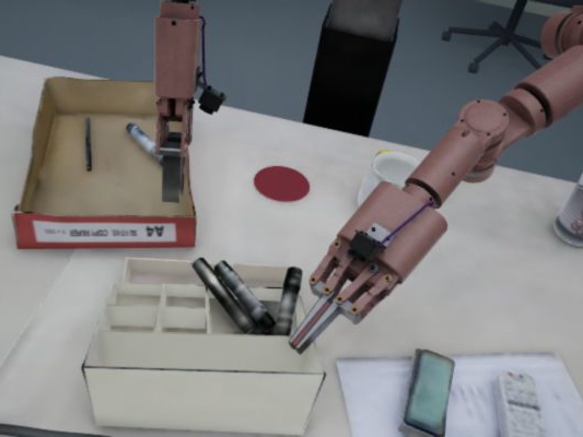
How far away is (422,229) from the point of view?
0.632m

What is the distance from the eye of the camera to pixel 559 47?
858 millimetres

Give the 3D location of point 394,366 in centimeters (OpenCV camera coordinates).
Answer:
(12.4, 18.0, 73.7)

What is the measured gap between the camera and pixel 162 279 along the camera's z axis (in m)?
0.779

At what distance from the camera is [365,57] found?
3.735 ft

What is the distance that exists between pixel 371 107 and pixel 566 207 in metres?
0.418

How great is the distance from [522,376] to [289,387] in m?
0.315

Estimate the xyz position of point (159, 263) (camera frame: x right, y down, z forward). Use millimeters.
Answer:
(-169, 58, 769)

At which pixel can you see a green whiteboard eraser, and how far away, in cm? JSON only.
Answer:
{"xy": [421, 406], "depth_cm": 66.5}

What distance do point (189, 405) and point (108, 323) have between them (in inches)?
5.41

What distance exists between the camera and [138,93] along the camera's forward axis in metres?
1.021

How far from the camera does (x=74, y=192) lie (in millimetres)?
877

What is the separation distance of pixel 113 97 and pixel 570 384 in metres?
0.808

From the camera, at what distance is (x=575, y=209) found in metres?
0.935

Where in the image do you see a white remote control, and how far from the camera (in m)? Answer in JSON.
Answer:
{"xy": [524, 415], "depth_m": 0.687}

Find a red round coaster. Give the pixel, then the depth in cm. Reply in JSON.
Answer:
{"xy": [283, 181], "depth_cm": 97.4}

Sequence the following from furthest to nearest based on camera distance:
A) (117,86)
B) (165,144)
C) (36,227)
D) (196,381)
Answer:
(117,86) → (36,227) → (165,144) → (196,381)

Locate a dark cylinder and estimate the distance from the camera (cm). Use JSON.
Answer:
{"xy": [226, 276], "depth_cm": 69.9}

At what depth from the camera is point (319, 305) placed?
61.8 cm

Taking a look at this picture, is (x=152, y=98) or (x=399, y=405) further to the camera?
(x=152, y=98)

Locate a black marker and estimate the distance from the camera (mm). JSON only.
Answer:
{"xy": [235, 310], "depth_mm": 687}

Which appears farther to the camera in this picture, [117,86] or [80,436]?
[117,86]
